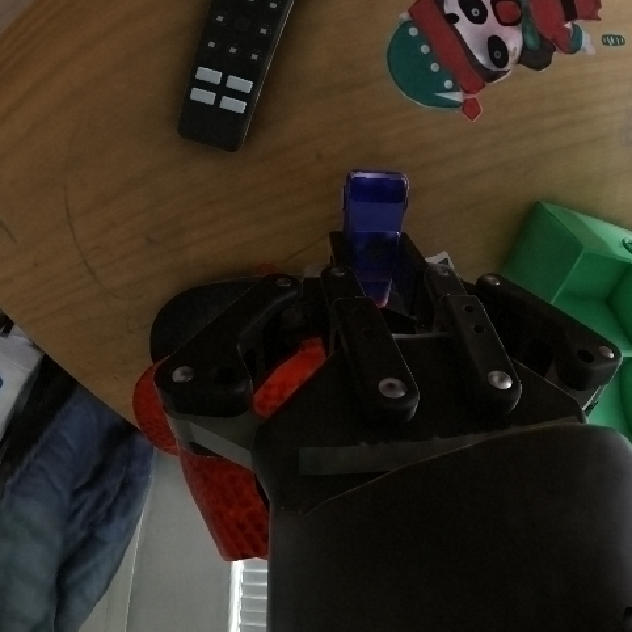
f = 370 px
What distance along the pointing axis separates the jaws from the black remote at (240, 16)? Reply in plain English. The remaining forward travel before the fingers are even with the black remote at (240, 16) is 0.7 cm.
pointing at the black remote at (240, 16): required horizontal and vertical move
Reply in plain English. To line the gripper up with the black remote at (240, 16), it should move 5.5 cm to the left and 10.4 cm up.
